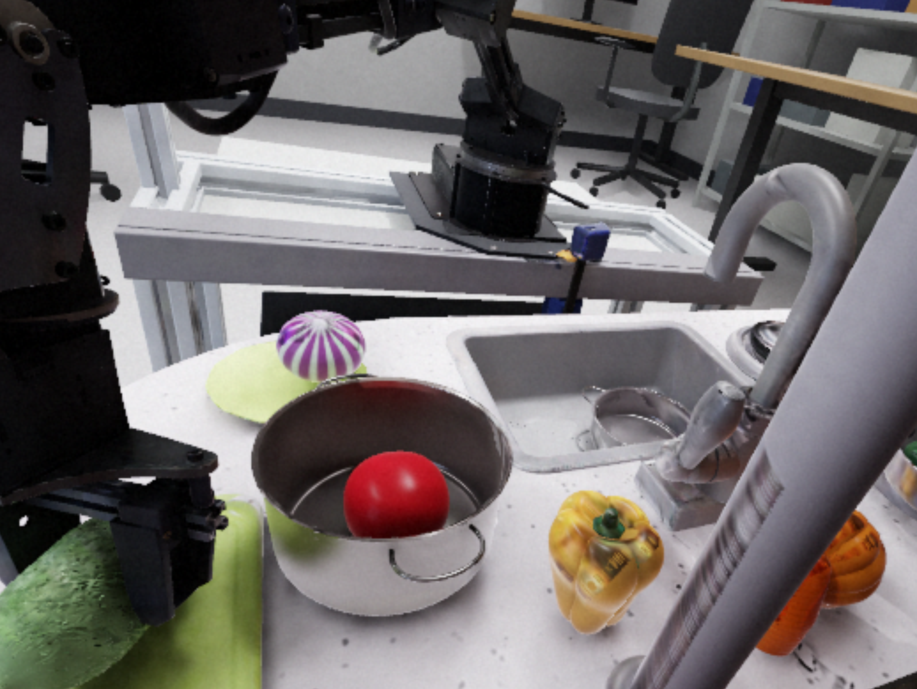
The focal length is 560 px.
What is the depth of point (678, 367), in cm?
54.4
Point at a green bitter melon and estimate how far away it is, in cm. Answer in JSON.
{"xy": [43, 631], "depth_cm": 17.1}
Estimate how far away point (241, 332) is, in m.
1.388
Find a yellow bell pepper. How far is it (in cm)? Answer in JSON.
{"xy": [592, 553], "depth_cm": 22.3}
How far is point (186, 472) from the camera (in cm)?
16.9
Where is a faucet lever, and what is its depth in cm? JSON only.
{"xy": [716, 424], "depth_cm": 27.1}
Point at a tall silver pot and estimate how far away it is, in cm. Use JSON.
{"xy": [370, 571], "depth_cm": 22.5}
